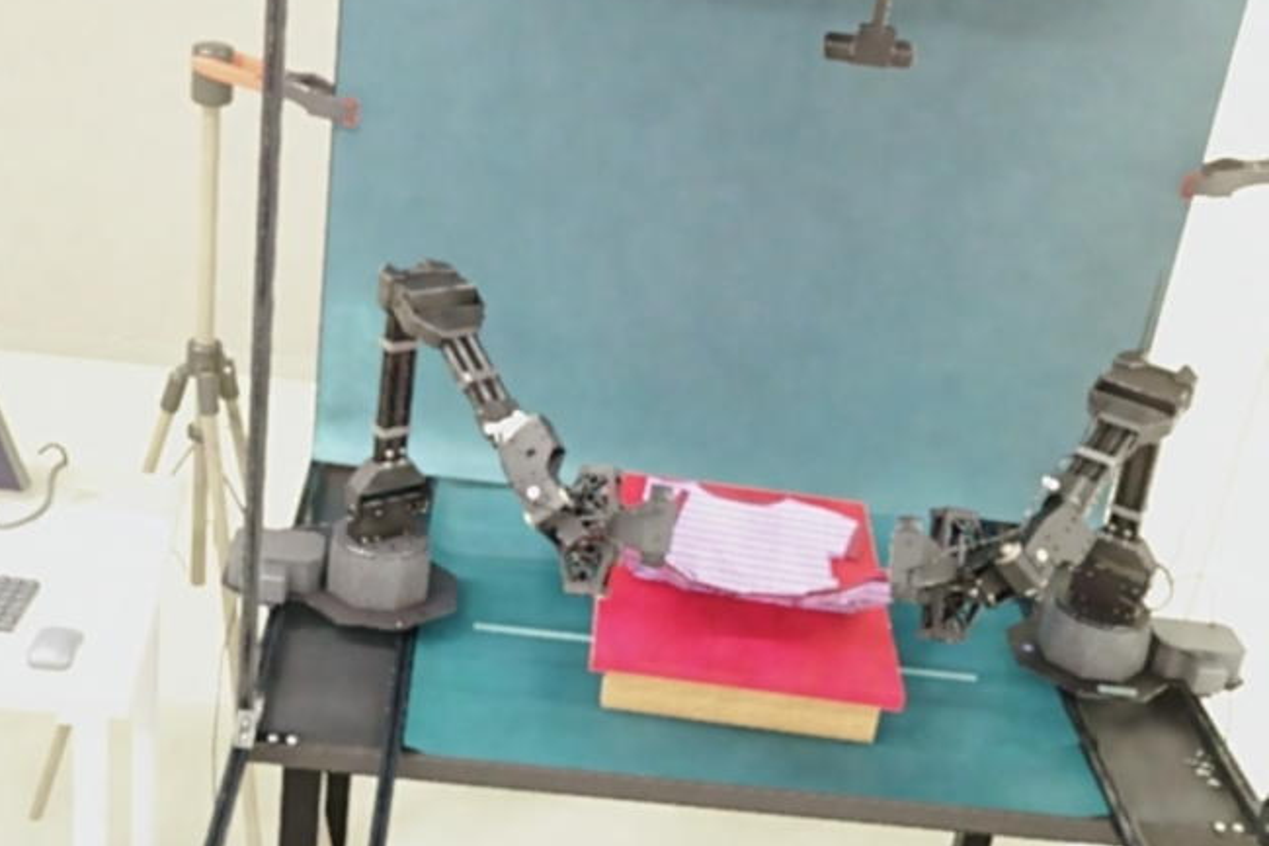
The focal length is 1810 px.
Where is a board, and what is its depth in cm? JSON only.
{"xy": [676, 647], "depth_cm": 217.4}
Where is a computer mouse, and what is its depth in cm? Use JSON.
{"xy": [65, 647], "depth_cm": 216.6}
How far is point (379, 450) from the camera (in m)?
2.224
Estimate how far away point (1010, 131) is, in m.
2.468
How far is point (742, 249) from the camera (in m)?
2.548
